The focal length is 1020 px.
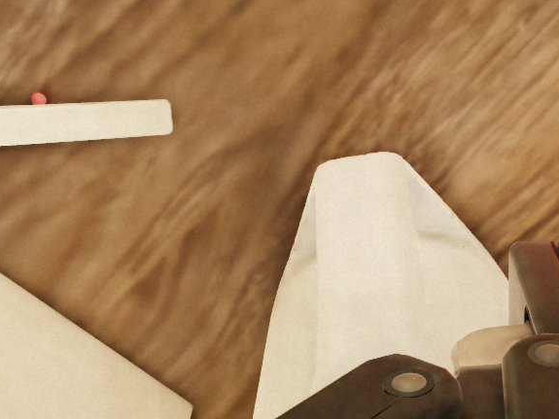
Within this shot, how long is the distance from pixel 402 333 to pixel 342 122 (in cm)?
9.1

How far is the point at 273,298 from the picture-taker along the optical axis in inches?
12.64

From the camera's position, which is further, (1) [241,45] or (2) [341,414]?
(1) [241,45]

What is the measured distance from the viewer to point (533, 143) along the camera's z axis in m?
0.294

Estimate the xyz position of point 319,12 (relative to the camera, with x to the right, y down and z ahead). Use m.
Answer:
(0.011, -0.054, 0.284)

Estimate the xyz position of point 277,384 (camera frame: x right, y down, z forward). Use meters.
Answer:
(0.000, 0.043, 0.251)

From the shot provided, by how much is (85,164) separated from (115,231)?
2.3 centimetres

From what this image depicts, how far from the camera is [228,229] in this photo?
1.026 ft

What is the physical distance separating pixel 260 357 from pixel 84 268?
0.062 m

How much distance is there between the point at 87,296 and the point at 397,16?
0.130 metres

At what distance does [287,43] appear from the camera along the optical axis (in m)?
0.289

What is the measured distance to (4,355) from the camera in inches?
11.60

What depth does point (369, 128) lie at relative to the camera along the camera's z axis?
29.6 centimetres

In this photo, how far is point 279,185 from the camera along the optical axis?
306 mm

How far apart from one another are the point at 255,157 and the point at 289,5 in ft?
0.151

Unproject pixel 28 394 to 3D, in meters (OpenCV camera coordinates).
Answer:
(-0.070, 0.052, 0.289)

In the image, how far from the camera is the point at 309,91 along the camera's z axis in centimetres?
29.4

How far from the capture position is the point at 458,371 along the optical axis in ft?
0.435

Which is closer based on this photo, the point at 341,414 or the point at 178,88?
the point at 341,414

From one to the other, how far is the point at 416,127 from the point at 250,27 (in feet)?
0.181
